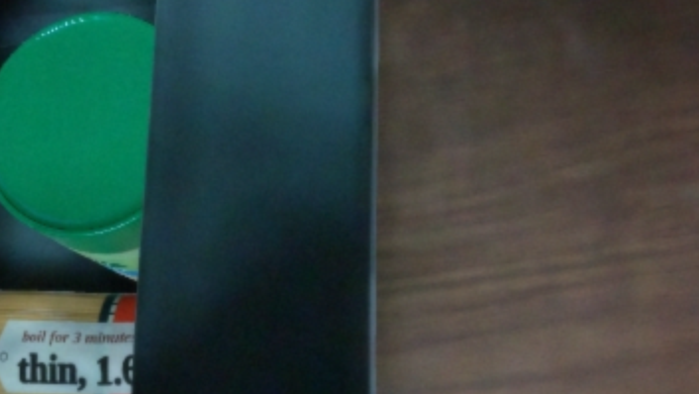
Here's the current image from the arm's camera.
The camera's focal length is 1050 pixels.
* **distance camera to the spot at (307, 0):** 97 millimeters.
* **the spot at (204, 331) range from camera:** 91 millimeters.
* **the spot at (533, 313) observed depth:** 362 millimeters.
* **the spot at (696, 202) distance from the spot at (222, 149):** 296 millimeters.
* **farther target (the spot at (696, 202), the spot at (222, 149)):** The spot at (696, 202).
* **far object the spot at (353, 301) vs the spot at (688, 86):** The spot at (688, 86).
